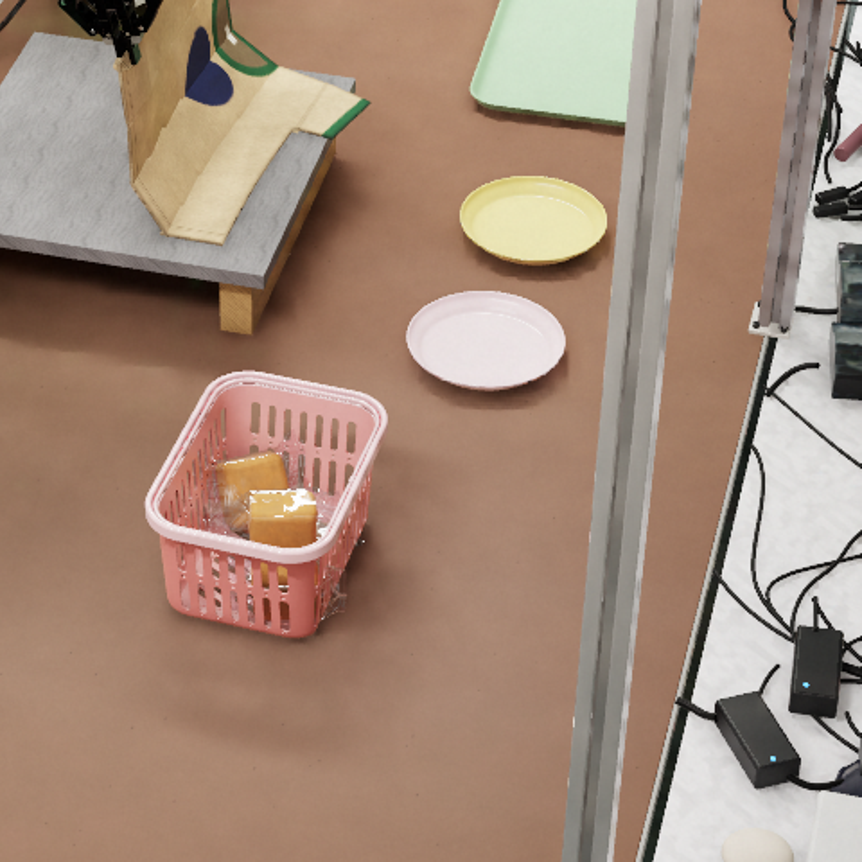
Based on this photo, what's the distance between the small pink basket seen at (239, 437) and the yellow plate seen at (523, 236)? Tell me briefly.

2.0 feet or so.

The black power adapter seen at (746, 719) less wide than 0.3 feet?

yes

